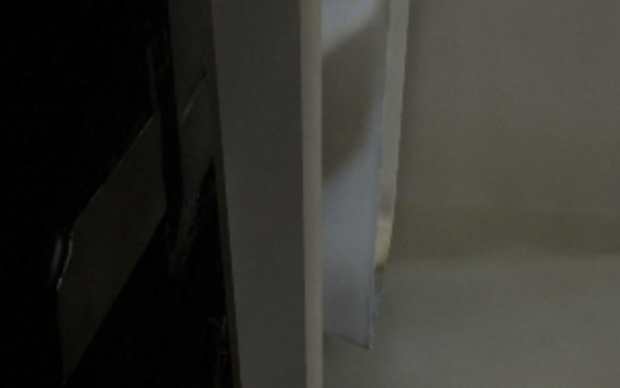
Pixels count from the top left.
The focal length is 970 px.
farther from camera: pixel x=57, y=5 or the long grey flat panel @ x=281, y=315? pixel x=57, y=5
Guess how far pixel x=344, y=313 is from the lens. 15 in
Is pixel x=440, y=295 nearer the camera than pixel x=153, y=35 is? no
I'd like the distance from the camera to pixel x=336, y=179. 14 in
